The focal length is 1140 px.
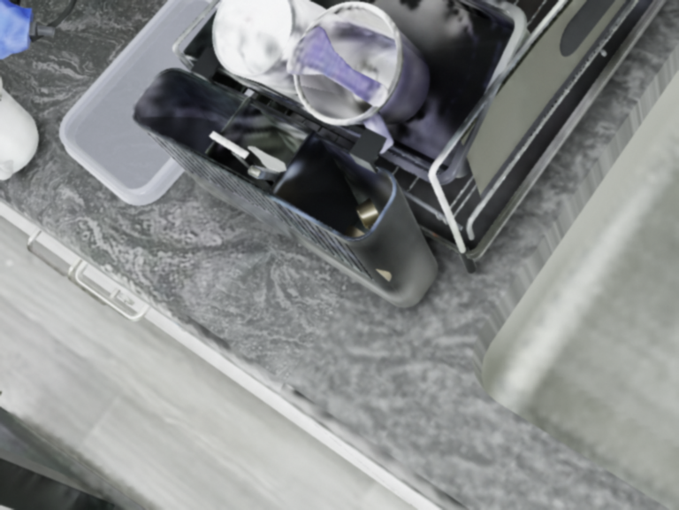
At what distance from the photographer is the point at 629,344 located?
1048 mm

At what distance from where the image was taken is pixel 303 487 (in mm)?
1874

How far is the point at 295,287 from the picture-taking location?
1.02 metres

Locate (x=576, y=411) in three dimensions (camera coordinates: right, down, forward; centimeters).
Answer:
(21.5, 14.2, 103.8)

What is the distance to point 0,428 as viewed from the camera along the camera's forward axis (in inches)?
79.78

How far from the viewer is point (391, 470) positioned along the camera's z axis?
927 mm

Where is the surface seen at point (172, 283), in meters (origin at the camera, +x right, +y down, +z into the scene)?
(-0.154, 0.027, 1.060)

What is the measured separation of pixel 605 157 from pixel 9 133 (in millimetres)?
574

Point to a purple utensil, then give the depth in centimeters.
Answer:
(301, 61), 88.1 centimeters

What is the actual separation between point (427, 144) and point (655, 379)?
314 mm

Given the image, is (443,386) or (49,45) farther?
(49,45)

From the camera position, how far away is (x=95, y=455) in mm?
2020

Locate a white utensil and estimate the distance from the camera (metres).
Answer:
(241, 157), 0.890 metres

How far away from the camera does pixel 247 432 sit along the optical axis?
1946 millimetres

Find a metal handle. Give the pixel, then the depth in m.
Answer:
[118,309], 1.223 m

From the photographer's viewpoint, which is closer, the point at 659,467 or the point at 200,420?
the point at 659,467

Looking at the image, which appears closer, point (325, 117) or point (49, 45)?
point (325, 117)

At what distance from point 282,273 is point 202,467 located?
3.273ft

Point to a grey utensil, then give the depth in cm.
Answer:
[265,158], 88.7 cm

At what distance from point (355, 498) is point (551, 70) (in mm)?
1096

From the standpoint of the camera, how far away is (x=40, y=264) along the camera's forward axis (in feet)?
7.32
